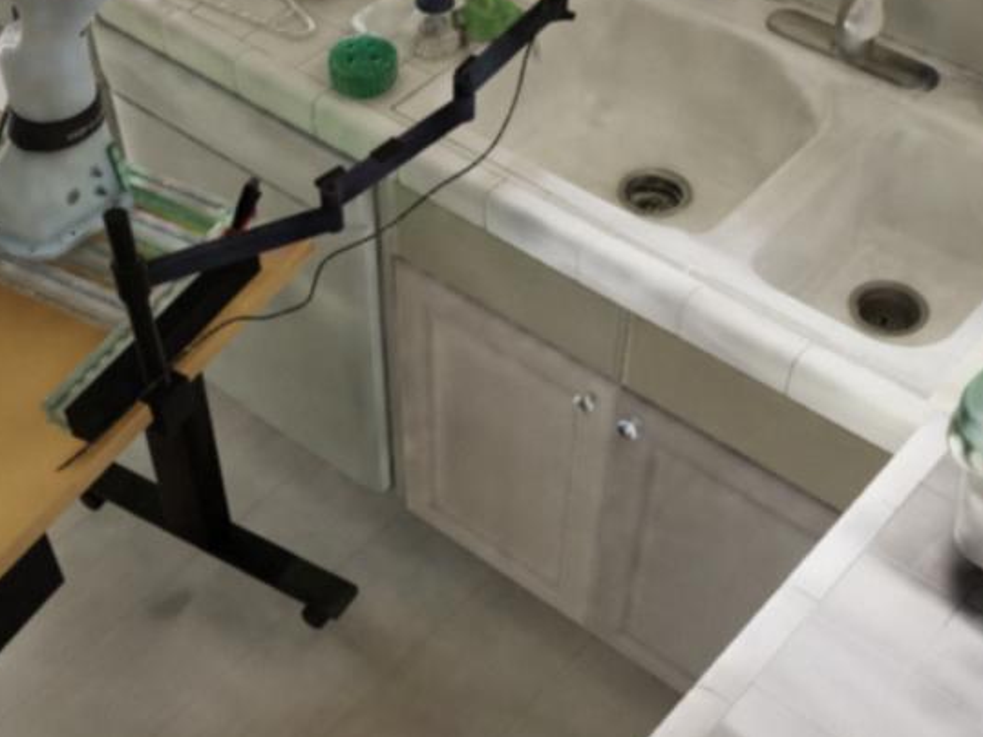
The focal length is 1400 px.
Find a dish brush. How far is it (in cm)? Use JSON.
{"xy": [435, 39], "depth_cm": 200.3}
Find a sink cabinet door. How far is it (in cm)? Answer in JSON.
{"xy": [494, 436], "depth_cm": 222.2}
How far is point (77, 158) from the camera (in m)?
1.79
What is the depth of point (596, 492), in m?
2.13
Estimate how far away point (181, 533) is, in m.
2.56
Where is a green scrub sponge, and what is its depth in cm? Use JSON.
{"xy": [373, 66], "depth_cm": 194.1}
